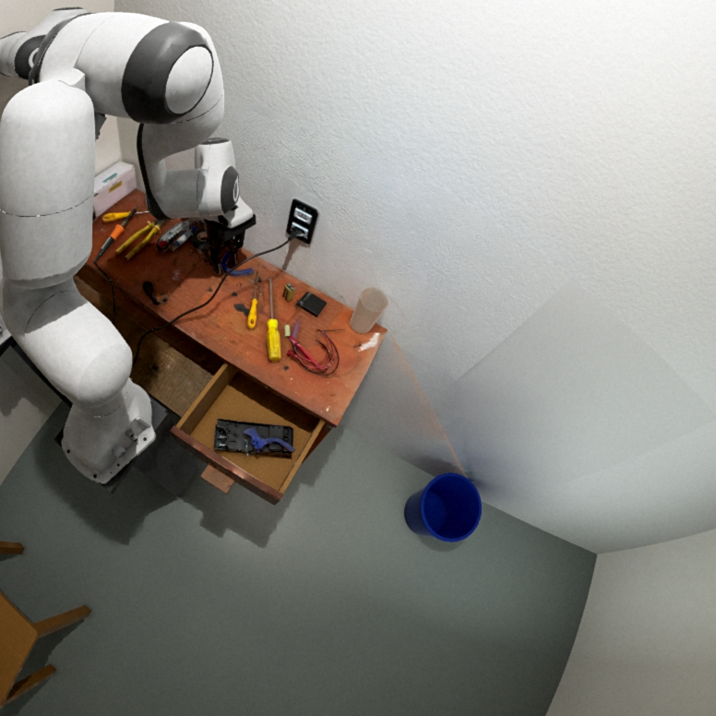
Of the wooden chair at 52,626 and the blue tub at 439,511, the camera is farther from the blue tub.
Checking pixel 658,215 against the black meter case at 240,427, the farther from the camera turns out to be the black meter case at 240,427.
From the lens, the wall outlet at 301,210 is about 77.1 cm away.
